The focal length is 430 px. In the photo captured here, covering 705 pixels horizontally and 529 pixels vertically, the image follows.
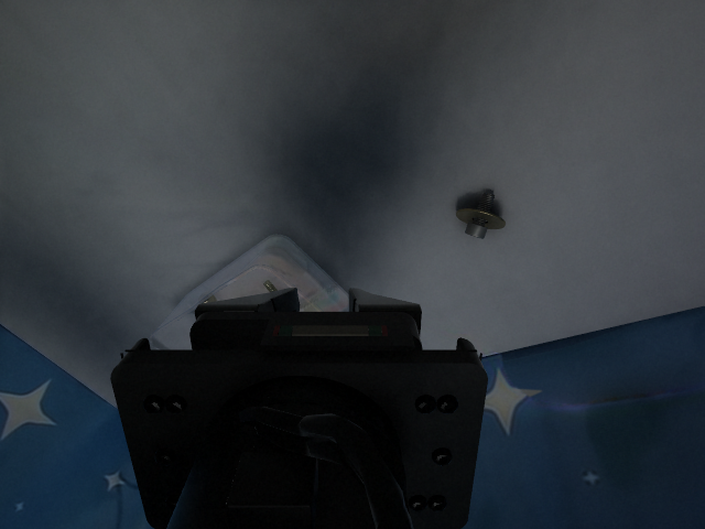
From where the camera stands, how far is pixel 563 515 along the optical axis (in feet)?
0.903

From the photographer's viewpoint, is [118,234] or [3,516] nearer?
[118,234]

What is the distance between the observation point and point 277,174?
29.3cm

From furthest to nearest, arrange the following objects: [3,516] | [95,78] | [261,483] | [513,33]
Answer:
[3,516]
[95,78]
[513,33]
[261,483]

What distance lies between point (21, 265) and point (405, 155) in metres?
0.341

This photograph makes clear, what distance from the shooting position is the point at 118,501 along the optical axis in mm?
499

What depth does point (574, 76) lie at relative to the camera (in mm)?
236

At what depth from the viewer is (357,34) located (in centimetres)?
23.4

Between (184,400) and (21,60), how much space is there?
0.869 ft

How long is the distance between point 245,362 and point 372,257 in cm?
22.0

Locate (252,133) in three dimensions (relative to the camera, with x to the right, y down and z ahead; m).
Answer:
(-0.064, -0.083, 0.276)

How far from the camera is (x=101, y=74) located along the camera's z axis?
0.262 meters

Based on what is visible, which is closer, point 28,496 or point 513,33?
point 513,33

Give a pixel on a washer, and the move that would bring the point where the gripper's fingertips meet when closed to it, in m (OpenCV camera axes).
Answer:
(492,218), offset (0.103, -0.047, 0.053)

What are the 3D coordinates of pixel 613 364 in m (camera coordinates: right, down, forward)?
(0.203, 0.078, 0.338)

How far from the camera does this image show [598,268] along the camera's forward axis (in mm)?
313

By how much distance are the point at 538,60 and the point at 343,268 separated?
0.188 m

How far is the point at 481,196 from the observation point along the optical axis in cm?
28.2
